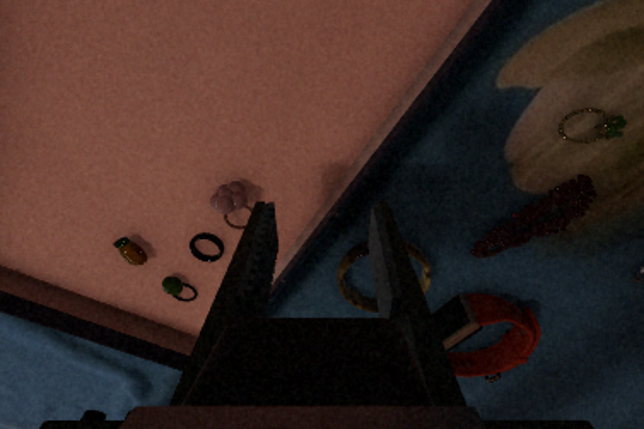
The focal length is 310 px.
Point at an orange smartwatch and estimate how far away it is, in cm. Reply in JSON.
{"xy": [448, 323], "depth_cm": 21.2}
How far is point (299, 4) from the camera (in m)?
0.129
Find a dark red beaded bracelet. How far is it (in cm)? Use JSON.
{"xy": [496, 238], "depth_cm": 18.8}
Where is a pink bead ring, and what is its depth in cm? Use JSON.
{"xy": [229, 195], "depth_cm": 16.4}
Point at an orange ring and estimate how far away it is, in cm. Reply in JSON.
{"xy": [140, 255], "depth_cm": 19.5}
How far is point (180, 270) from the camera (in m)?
0.213
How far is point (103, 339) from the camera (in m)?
0.215
